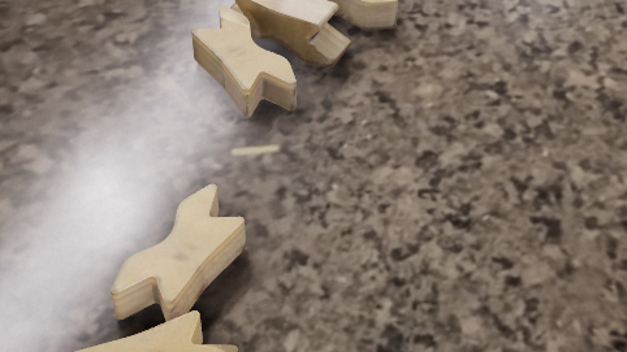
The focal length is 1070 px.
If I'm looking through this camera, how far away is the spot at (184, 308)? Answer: It's about 38.4 cm away.
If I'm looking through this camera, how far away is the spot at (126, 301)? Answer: It's about 38.1 cm away.
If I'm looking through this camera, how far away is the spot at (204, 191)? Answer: It's about 40.5 cm away.
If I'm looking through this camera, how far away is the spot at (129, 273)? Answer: It's about 38.0 cm away.
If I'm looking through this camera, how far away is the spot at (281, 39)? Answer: It's about 47.5 cm away.
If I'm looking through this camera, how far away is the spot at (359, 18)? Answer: It's about 48.8 cm away.
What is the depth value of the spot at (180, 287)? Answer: I'd estimate 37.6 cm.
